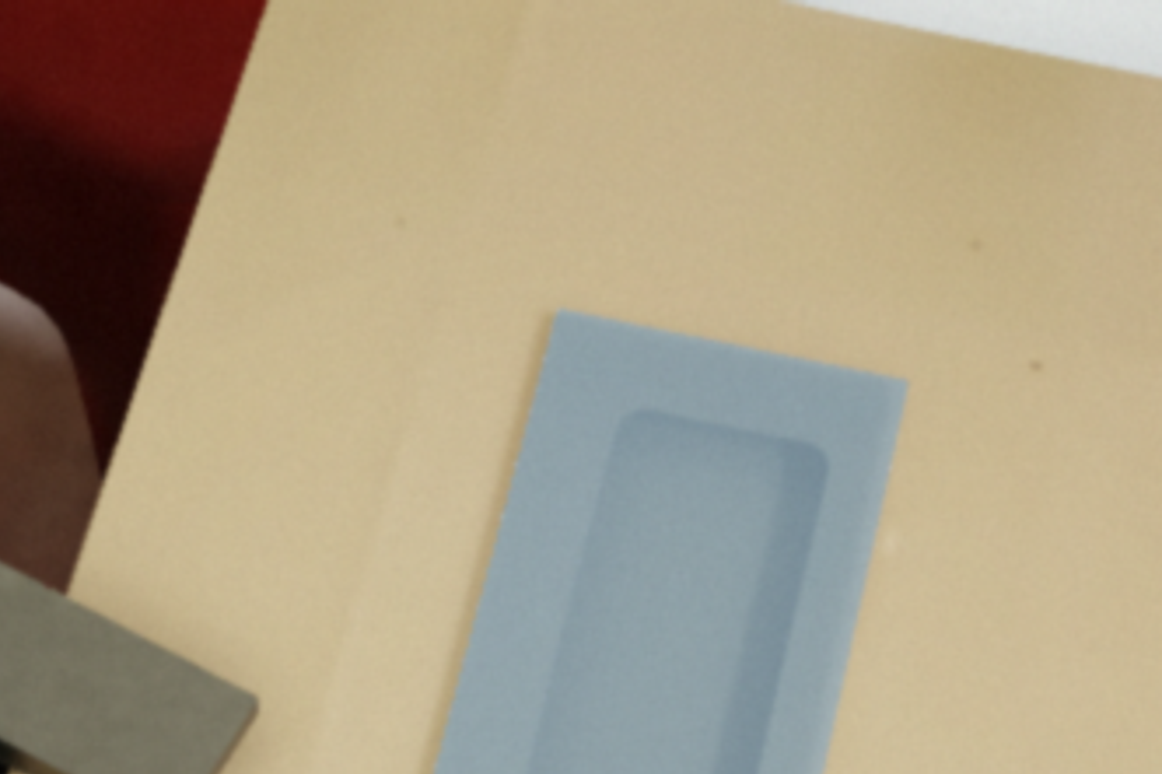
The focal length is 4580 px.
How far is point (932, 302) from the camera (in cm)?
67.7
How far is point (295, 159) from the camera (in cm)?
68.9
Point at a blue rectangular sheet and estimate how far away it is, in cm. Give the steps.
Pixel: (635, 593)
Edges: (483, 584), (846, 665)
Apparent size = √((846 − 483)² + (665 − 584)²) = 372 px
Actual size ≈ 5.2 cm
Depth = focal length × actual size ÷ apparent size = 4580 × 5.2 ÷ 372 = 64.0 cm
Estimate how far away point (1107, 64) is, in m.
0.71
